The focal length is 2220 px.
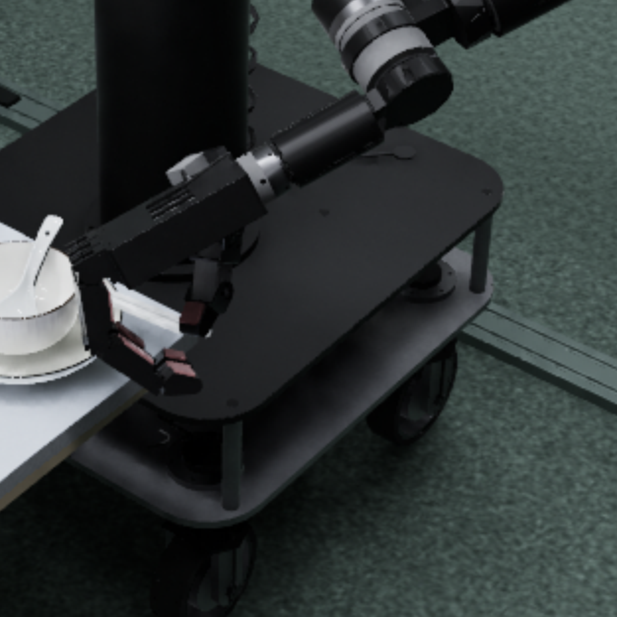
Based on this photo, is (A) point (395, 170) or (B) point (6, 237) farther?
(A) point (395, 170)

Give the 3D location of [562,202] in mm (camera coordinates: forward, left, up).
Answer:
(3315, -378, 159)

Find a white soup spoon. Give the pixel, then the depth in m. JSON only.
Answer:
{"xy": [14, 306], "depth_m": 1.999}

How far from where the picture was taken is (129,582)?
2.68 meters

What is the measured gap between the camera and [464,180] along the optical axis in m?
2.66

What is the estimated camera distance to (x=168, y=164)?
2.40m

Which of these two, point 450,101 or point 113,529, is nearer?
point 113,529

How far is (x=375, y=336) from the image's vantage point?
8.704ft

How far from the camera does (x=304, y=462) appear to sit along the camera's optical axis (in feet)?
8.12

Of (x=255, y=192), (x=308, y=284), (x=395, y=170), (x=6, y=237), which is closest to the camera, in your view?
(x=255, y=192)

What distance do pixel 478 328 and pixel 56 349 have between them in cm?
115.3

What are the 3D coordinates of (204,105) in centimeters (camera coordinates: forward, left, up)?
(236.4, 11.2, 21.7)

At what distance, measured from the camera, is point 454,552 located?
8.972 ft

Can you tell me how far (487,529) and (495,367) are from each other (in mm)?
311

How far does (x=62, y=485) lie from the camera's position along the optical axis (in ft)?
9.20

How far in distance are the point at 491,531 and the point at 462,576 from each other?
89 mm

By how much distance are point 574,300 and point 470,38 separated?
1.30 meters

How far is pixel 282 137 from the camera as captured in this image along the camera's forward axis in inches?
72.30
